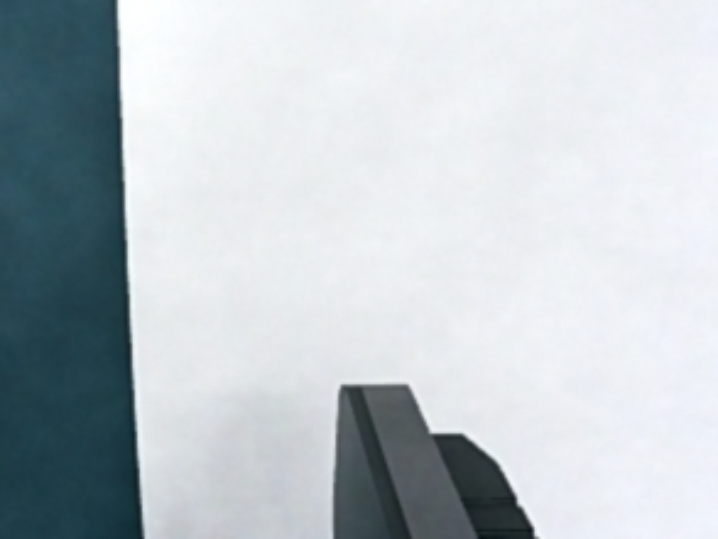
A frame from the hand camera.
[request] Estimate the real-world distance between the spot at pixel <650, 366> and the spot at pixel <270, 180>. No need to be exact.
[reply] 7cm.
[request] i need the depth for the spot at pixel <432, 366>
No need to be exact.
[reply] 15cm.
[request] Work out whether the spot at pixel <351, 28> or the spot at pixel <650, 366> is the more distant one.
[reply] The spot at pixel <650, 366>.
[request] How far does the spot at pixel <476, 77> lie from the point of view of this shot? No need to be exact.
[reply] 13cm.
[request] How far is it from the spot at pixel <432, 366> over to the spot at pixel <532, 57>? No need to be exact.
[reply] 5cm.
